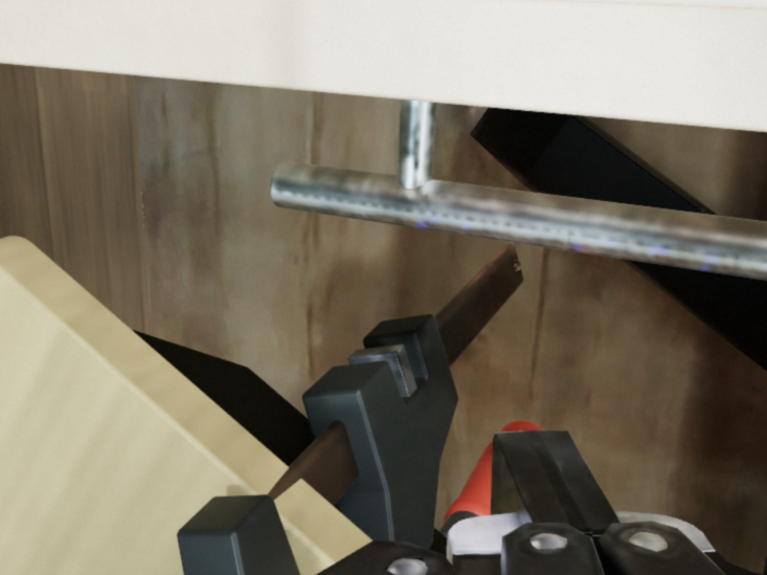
Relative to the gripper, is the spot at (76, 470) on the left?
yes

Required end-effector translation to the spot at (60, 304)? Give it in centimetres.
left 11.0 cm, up 0.5 cm, forward 9.9 cm

Straight-line distance, gripper fingertips to the spot at (451, 337)? Give it in centimetres.
roughly 18.6 cm

